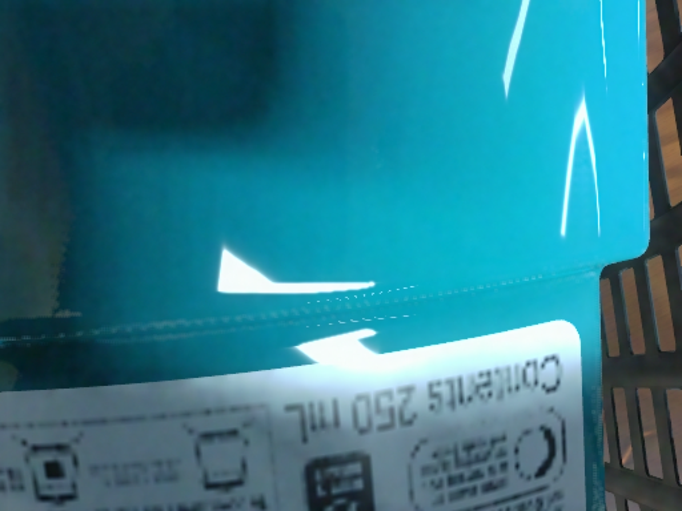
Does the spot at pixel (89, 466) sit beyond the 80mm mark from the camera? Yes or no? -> No
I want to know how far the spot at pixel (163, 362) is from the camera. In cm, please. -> 6.1
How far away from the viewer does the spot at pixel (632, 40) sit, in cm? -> 6.6
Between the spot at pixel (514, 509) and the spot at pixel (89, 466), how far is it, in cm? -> 3.8
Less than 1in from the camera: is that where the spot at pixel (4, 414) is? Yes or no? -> No
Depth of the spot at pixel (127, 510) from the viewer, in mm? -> 63
